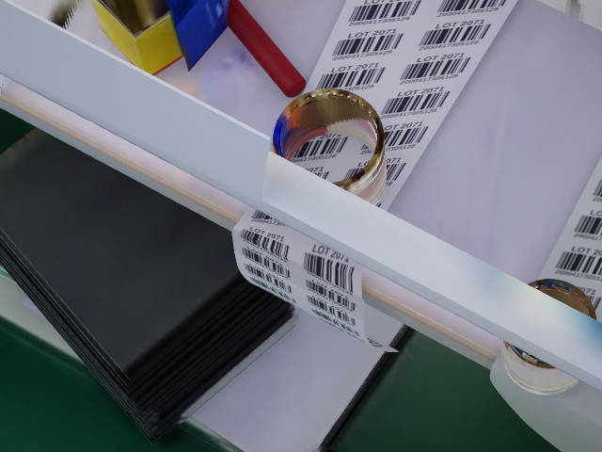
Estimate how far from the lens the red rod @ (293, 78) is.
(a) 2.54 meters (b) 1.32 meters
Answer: (b) 1.32 meters
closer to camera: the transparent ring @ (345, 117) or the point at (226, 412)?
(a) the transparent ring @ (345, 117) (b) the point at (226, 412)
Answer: (a) the transparent ring @ (345, 117)
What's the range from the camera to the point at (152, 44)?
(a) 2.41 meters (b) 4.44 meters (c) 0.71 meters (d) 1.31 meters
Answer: (d) 1.31 meters
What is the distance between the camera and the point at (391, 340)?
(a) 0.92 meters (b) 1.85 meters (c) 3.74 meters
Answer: (b) 1.85 meters
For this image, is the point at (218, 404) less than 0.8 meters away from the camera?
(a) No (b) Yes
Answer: (a) No
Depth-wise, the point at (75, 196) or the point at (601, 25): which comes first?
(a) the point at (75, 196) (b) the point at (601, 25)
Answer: (b) the point at (601, 25)
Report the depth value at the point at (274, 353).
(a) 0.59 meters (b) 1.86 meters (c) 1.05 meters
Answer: (b) 1.86 meters
